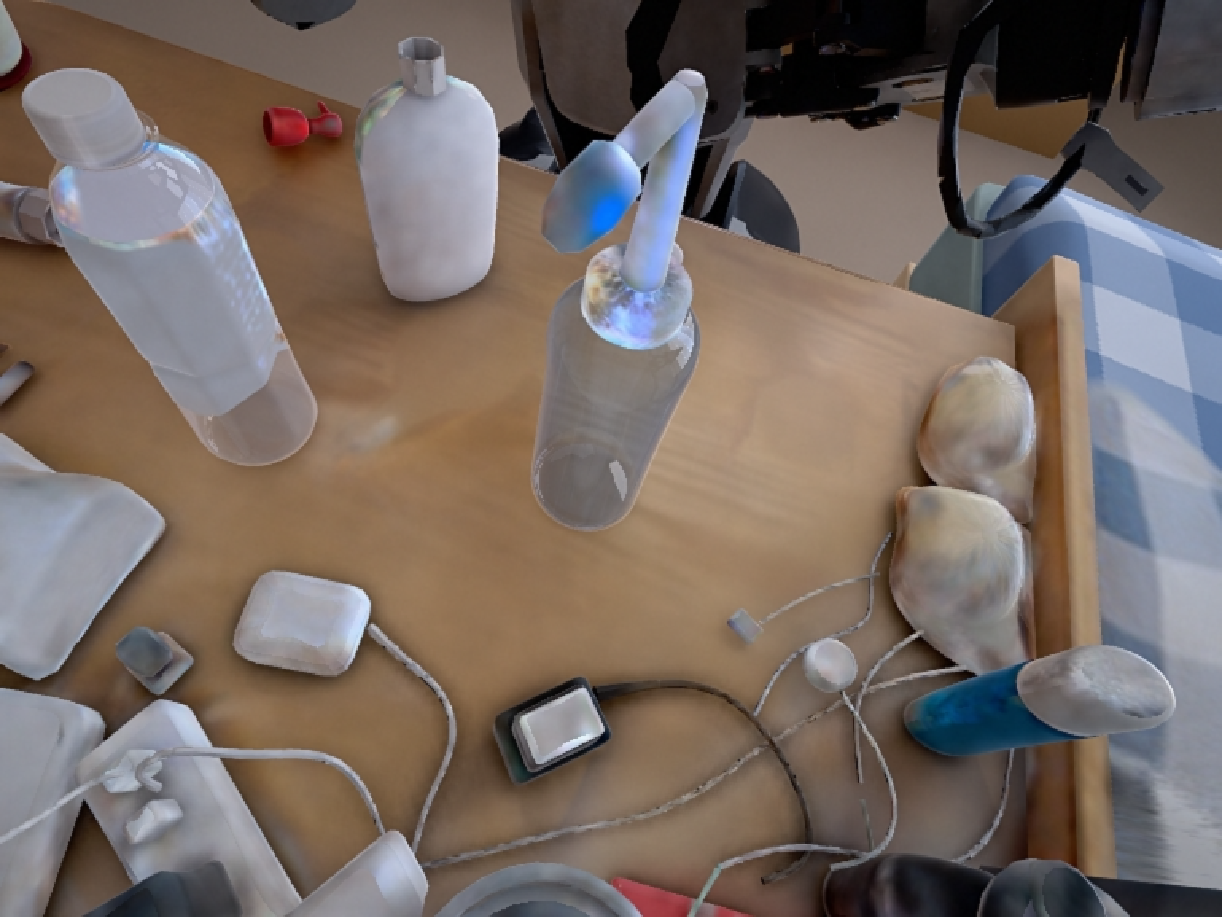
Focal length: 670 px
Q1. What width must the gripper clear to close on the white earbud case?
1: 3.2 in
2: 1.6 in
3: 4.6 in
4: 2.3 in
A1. 4

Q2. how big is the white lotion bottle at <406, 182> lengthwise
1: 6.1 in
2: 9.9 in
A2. 1

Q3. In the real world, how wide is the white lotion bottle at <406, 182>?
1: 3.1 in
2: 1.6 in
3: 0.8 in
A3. 1

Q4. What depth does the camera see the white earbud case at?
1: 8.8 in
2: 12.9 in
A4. 2

